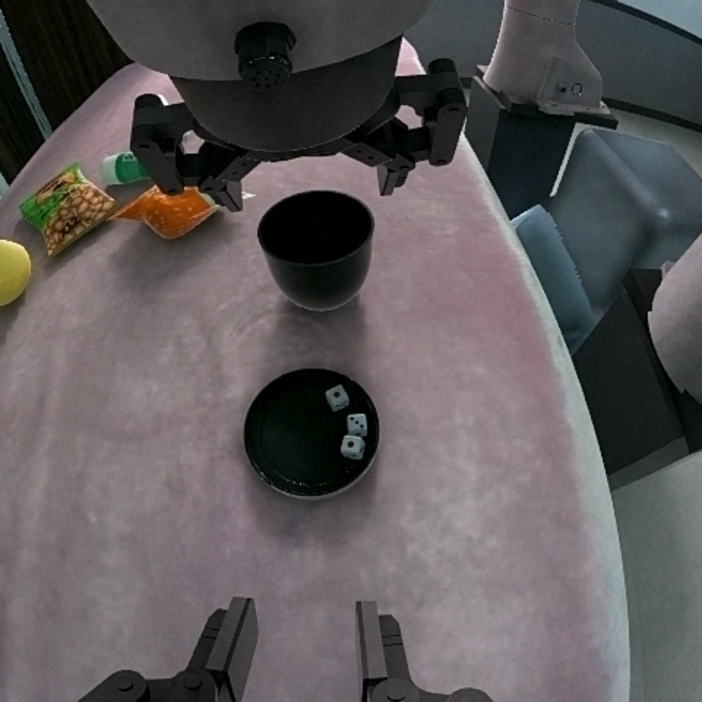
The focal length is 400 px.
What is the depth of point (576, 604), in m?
0.177
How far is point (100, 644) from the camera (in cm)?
17.3
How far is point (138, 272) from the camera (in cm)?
33.1
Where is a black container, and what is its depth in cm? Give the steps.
Position in the image: (309, 458)
Edge pixels: (264, 480), (359, 386)
Span in the image = sqrt((359 - 264)**2 + (480 - 386)**2) = 134 px
Real span ~ 8.4 cm
Distance = focal length * real span / span in the image = 400 * 8.4 / 134 = 25.1 cm
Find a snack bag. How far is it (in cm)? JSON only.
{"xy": [73, 202], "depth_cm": 36.9}
